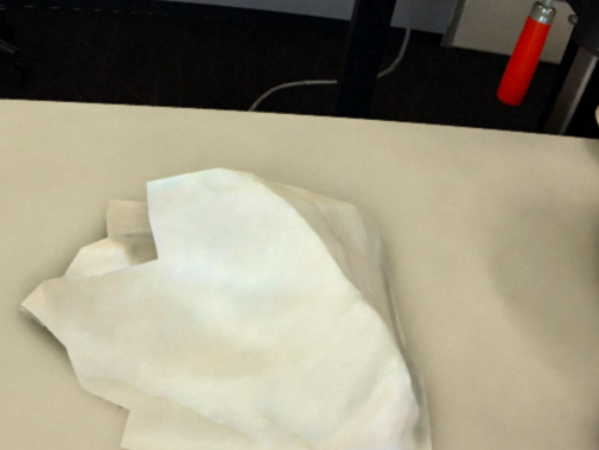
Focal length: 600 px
(1) Depth reading at the spot at 348,215, in mm?
Solution: 246
(2) What's the depth of the white napkin at pixel 262,352 in this frame, in mm?
Solution: 200
(3) distance from camera to the spot at 205,75, in mm?
Solution: 2020
(4) The spot at 443,276 — depth, in mm?
Solution: 258
(5) Tell me how far into the scene the spot at 485,185 sits, measured from the camera. Answer in mm.
Solution: 322
(6) Find the depth of the spot at 113,352. Answer in mm.
Solution: 195
